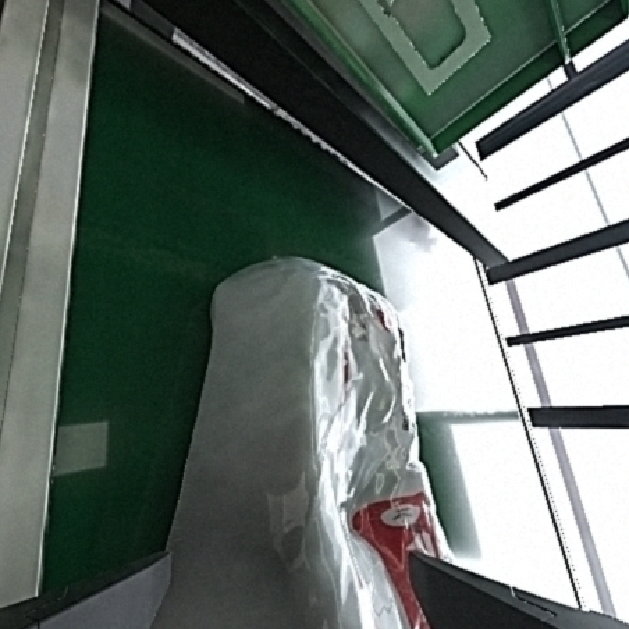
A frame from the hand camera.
the point at (192, 526) range from camera (cm): 11.5
the point at (248, 373) depth (from camera) (cm): 14.6
the point at (148, 18) camera range (cm): 28.4
the point at (196, 267) camera range (cm): 20.6
shallower of the point at (102, 478) and the point at (155, 352): point at (102, 478)
estimated depth of the point at (390, 533) (cm): 16.8
d(the point at (248, 373), the point at (155, 352)) (cm): 7.0
